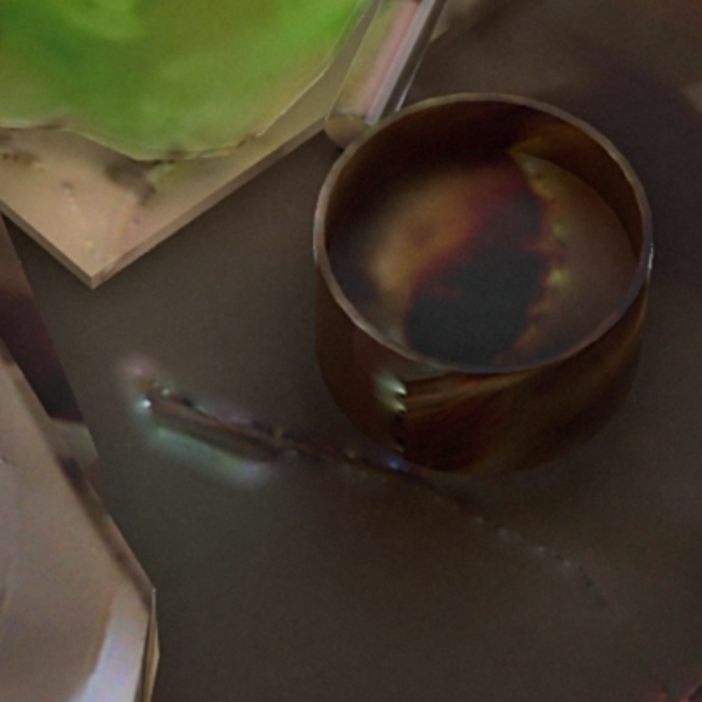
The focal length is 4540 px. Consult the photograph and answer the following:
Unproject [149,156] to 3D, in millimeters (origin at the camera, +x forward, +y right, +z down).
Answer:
(589, -26, -25)

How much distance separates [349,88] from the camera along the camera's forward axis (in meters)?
0.59

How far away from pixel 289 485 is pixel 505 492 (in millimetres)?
27

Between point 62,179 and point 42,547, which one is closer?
point 42,547

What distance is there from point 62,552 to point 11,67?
0.09 metres

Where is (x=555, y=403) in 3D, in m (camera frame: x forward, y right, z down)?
(0.559, 0.025, 0.006)

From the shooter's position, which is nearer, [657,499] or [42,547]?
[42,547]

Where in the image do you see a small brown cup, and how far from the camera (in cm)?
(468, 291), 56.9 cm

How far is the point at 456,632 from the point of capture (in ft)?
1.84

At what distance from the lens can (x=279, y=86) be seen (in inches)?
23.38

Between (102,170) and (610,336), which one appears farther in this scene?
(102,170)

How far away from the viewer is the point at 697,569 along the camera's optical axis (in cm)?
56.6

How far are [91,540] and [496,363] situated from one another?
0.06 meters

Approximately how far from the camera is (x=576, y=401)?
0.56 metres

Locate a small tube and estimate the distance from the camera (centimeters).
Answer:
(386, 91), 59.3 centimeters

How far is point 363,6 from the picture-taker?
23.71 inches

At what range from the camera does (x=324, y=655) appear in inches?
22.04

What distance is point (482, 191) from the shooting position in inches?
22.70

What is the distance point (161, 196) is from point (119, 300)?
0.01 metres
